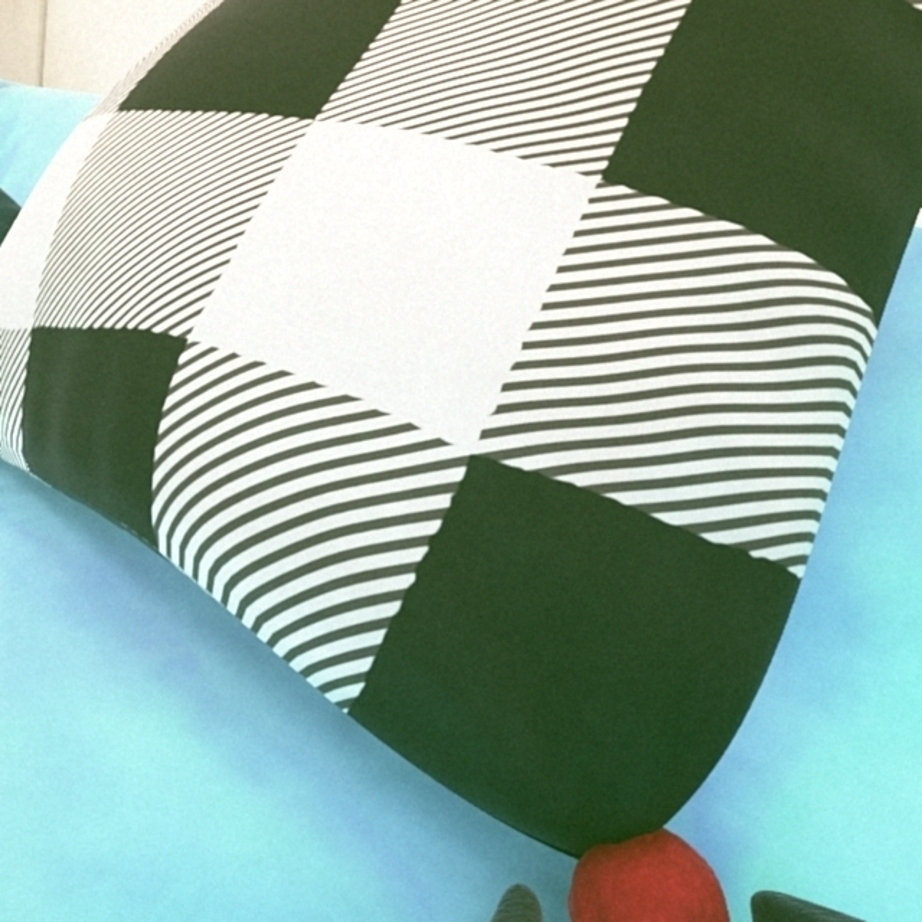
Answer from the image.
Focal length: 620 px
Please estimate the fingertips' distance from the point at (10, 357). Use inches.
~9.5 inches

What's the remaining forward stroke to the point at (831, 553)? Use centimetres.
~7.1 centimetres

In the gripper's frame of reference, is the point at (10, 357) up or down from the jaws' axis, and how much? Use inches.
up 5.6 inches

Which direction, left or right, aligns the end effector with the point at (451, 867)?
left

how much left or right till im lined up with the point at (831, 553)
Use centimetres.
right 9.1 centimetres

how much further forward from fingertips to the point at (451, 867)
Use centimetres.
~1.6 centimetres

